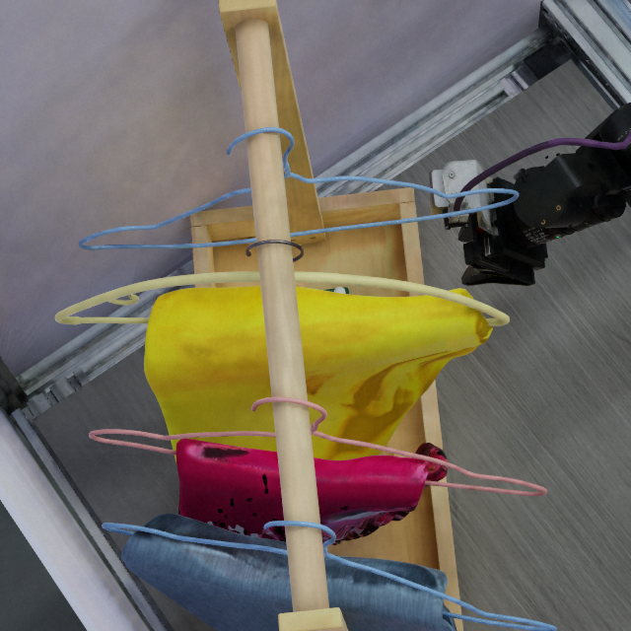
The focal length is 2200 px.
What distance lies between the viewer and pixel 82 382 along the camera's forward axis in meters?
2.363

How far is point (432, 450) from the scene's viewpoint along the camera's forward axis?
206.5cm

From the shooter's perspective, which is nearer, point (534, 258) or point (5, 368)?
point (534, 258)

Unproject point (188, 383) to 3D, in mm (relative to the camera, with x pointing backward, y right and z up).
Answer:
(-1977, -114, -61)

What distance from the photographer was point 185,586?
193.1 cm

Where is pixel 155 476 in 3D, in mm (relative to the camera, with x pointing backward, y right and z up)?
(-2307, -168, -169)

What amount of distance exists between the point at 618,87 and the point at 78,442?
0.701 metres

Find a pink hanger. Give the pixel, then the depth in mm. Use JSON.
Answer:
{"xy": [329, 438], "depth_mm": 1823}

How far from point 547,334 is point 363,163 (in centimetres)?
30.1

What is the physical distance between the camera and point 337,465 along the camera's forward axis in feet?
6.304

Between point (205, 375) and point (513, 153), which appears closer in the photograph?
point (205, 375)

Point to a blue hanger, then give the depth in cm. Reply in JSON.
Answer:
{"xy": [289, 148], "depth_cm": 183.0}

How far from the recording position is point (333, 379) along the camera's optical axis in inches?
80.74

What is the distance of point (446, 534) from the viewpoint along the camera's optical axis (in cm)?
220.7

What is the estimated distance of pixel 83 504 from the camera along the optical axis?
7.634 ft

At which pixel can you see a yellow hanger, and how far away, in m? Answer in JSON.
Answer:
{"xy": [219, 277], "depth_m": 1.841}

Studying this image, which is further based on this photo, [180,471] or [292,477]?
[180,471]

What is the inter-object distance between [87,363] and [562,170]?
0.630 meters

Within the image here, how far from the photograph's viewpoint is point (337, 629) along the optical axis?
1647mm

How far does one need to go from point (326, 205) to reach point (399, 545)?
1.208ft
